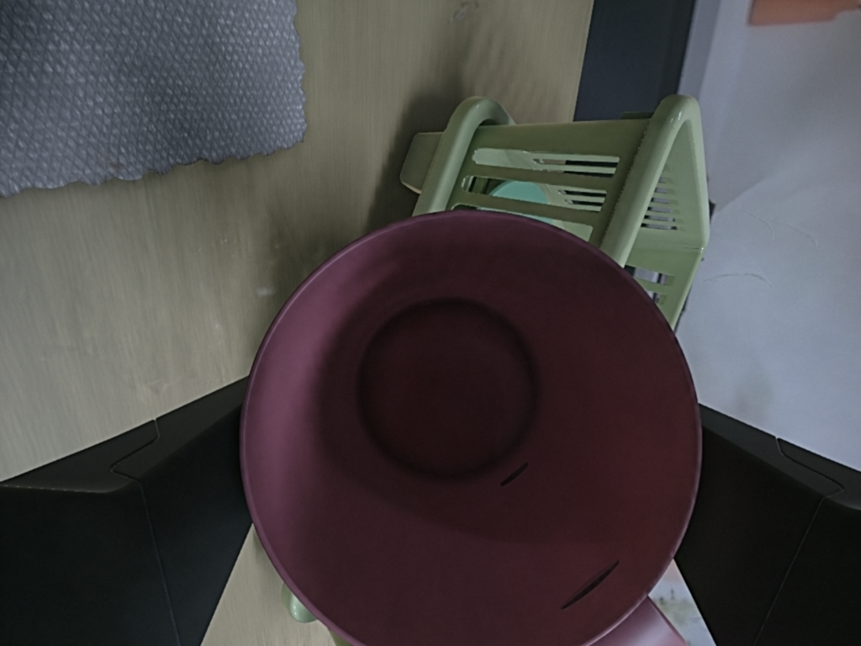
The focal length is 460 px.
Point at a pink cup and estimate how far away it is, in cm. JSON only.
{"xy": [409, 420], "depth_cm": 16.2}
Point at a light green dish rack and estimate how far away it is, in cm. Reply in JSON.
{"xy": [495, 147], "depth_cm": 30.2}
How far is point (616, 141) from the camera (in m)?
0.254
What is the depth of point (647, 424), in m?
0.091
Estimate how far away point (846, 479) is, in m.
0.063
